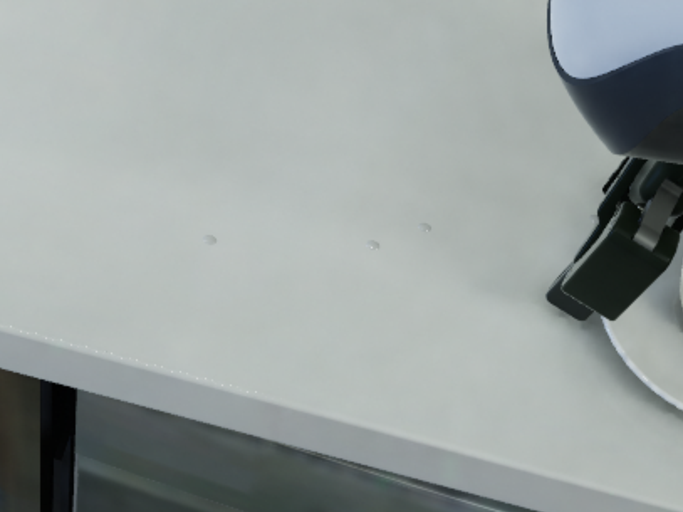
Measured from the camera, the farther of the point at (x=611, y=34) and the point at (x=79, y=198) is the point at (x=79, y=198).
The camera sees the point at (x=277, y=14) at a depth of 81cm.
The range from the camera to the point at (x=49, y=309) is 70cm.
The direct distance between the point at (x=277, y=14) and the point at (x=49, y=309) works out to 21cm.
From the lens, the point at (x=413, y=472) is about 72cm away.
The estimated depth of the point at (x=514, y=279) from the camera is 74cm.
